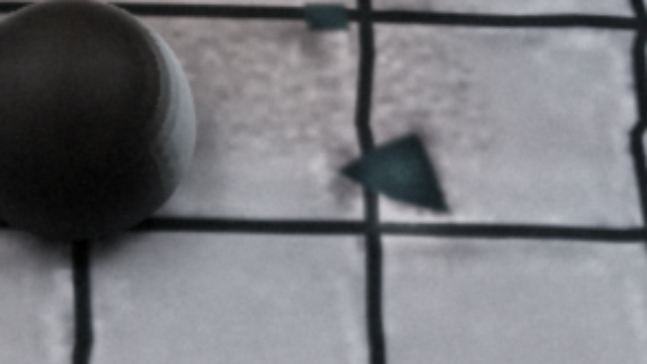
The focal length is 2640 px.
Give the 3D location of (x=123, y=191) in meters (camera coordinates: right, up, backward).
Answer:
(-0.031, -0.002, -0.415)

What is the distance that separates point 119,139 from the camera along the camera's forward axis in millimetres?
410

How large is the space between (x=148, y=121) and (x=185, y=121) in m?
0.010

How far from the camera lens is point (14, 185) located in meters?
0.413

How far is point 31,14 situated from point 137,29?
1.7cm

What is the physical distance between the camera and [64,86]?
1.344ft

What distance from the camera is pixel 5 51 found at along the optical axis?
0.413 m

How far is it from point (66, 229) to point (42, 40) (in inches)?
1.19

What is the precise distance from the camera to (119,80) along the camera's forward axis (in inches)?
16.21

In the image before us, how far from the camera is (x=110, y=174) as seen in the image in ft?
1.351

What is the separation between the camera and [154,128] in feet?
1.359

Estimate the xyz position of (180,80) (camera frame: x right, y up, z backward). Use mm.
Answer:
(-23, 16, -423)

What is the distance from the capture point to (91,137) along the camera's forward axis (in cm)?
40.9
